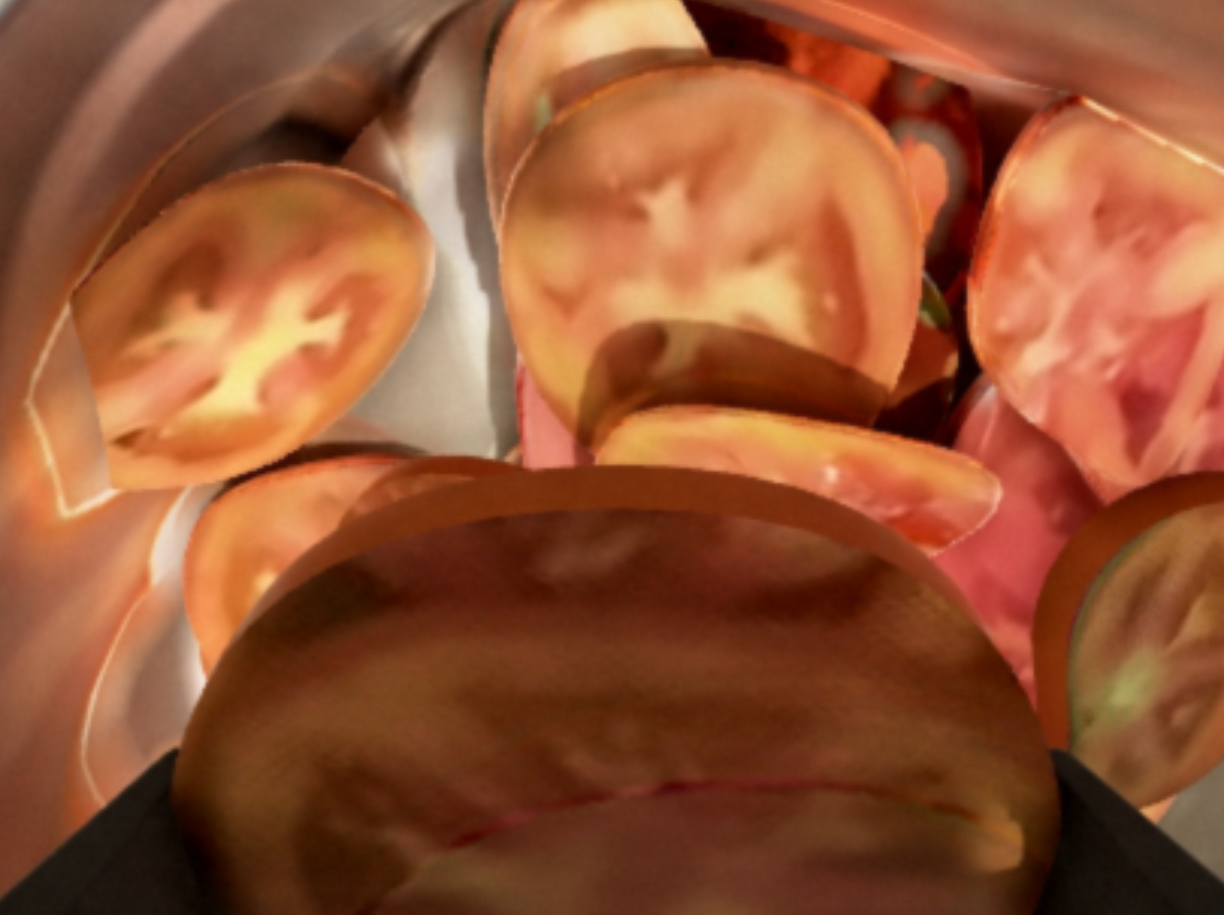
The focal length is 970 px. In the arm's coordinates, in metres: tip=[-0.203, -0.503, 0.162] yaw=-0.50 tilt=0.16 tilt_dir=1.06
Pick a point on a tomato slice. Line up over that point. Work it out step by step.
Tomato slice: pixel (191, 366)
Where the gripper would land: (611, 441)
Gap right in the image: about -0.070 m
Gap up in the image: about 0.015 m
Image right, in the arm's axes = (cos(yaw), sin(yaw)) = (cos(-0.50), sin(-0.50)) = (0.878, -0.479)
Image up, in the arm's axes = (-sin(yaw), cos(yaw)) = (0.479, 0.878)
Move = gap right * image right + gap up * image up = -0.070 * (0.878, -0.479) + 0.015 * (0.479, 0.878) = (-0.054, 0.047) m
New position = tip + move = (-0.203, -0.503) + (-0.054, 0.047) = (-0.257, -0.456) m
Distance to move = sqrt((-0.054)^2 + 0.047^2) = 0.072 m
Lined up before the move (within 0.02 m)? 0.072 >= 0.02, so no
